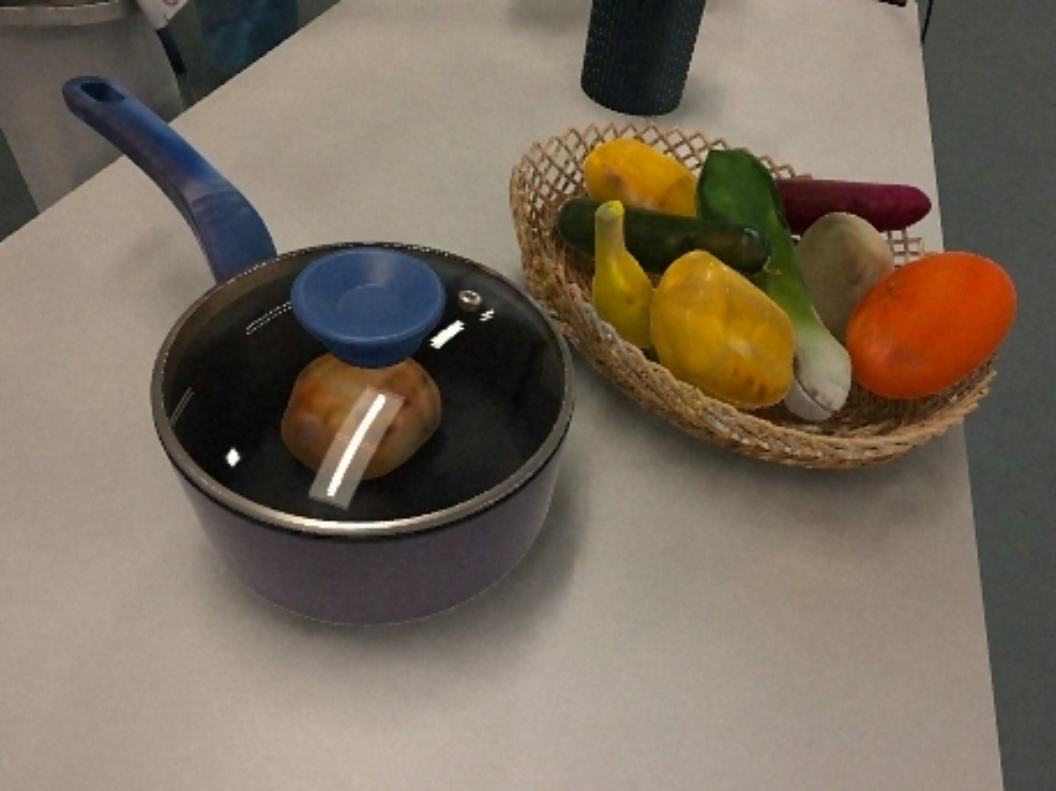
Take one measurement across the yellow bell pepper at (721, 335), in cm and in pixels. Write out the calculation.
Physical size ≈ 8.7 cm
Edge pixels: (654, 292), (791, 380)
Apparent size = √((791 − 654)² + (380 − 292)²) = 163 px
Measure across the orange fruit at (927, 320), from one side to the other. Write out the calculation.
Physical size ≈ 7.3 cm
Edge pixels: (894, 271), (965, 377)
Apparent size = √((965 − 894)² + (377 − 271)²) = 128 px
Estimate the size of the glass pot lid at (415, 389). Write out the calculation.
Physical size ≈ 16.8 cm
Edge pixels: (150, 389), (574, 389)
Apparent size = 574 − 150 = 424 px
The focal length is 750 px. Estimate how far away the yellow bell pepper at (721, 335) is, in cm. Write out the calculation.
Distance = focal length × physical size ÷ apparent size = 750 × 8.7 ÷ 163 = 40.0 cm
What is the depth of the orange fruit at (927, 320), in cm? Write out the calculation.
Distance = focal length × physical size ÷ apparent size = 750 × 7.3 ÷ 128 = 42.8 cm
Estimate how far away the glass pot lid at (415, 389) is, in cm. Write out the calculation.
Distance = focal length × physical size ÷ apparent size = 750 × 16.8 ÷ 424 = 29.7 cm
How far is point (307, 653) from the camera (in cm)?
32.4
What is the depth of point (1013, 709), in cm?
119.5
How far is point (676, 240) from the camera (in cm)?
42.5
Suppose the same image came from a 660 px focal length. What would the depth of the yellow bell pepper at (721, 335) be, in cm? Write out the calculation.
Distance = focal length × physical size ÷ apparent size = 660 × 8.7 ÷ 163 = 35.2 cm
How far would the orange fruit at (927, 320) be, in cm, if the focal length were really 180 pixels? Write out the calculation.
Distance = focal length × physical size ÷ apparent size = 180 × 7.3 ÷ 128 = 10.3 cm
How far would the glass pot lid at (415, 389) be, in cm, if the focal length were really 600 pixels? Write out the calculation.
Distance = focal length × physical size ÷ apparent size = 600 × 16.8 ÷ 424 = 23.8 cm
